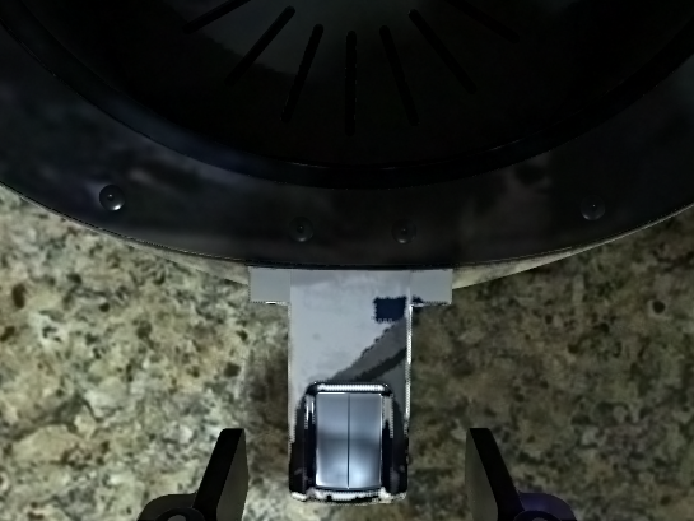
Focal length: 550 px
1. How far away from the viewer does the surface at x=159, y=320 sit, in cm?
28 centimeters
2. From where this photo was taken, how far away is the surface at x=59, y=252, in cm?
28 centimeters
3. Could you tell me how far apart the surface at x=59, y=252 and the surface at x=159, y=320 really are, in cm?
6 centimeters
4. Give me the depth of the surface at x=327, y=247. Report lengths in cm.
13 centimeters
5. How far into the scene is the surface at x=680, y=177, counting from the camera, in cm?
13 centimeters
